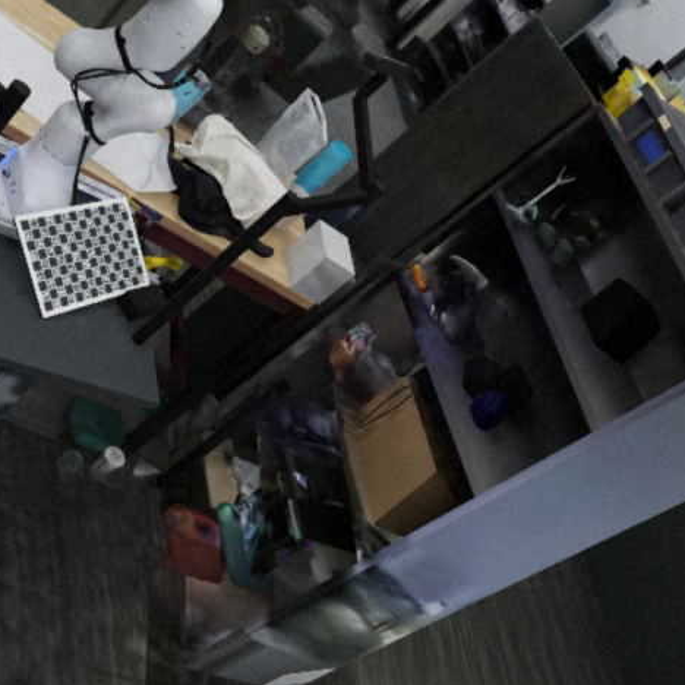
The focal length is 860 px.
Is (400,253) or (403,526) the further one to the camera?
(400,253)

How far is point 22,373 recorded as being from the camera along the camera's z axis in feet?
5.194

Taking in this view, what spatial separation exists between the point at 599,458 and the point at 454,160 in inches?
45.22

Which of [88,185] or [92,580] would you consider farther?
[92,580]

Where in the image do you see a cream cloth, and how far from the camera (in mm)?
(234, 164), 2289 mm

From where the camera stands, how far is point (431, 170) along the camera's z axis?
2832mm

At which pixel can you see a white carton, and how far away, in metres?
(331, 255), 2.402 metres

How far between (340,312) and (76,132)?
4.602ft

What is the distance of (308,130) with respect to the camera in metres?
2.608

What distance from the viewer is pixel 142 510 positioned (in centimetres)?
296.3

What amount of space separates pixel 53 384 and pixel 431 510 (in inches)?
54.78

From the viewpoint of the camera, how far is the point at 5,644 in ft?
7.627

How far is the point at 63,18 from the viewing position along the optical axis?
2354 mm

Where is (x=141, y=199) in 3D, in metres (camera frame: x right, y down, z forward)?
(-0.507, -0.360, 2.147)

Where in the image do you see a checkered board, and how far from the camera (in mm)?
(92,271), 1762 mm

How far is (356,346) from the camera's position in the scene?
2.681m

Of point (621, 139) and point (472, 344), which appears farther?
point (472, 344)

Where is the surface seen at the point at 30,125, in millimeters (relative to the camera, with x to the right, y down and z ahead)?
(-727, -506, 1979)

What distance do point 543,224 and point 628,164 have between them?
32.5 cm

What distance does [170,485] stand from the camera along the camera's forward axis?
9.627 feet
